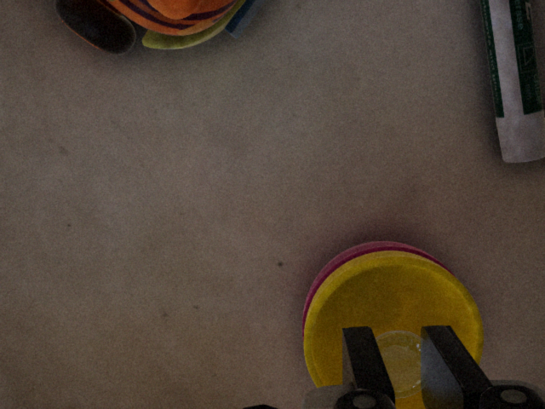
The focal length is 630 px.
Operator: Depth estimate for the marker, please. (in cm) Reply in plain English.
Robot: From the viewpoint of this photo, the marker is 22.3 cm away.
Operator: Find the gripper-frame vertical offset from the pointing axis to the marker. (in cm) Reply in plain English.
Robot: Looking through the wrist camera, the vertical separation between the gripper's forward line and the marker is 5.8 cm up.
Operator: What lateral correction lines the TCP up with the marker? (in cm) Reply in plain English.
Robot: The TCP must translate sideways to align with the marker, by 5.6 cm right.
